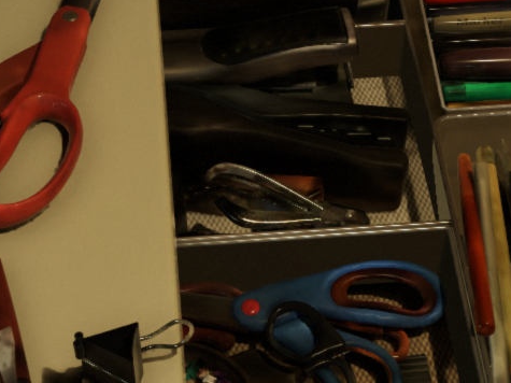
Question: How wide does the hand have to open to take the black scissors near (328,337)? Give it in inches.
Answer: approximately 1.4 inches

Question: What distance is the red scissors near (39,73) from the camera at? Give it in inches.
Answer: approximately 22.3 inches

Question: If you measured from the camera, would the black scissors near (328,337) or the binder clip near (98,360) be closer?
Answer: the binder clip

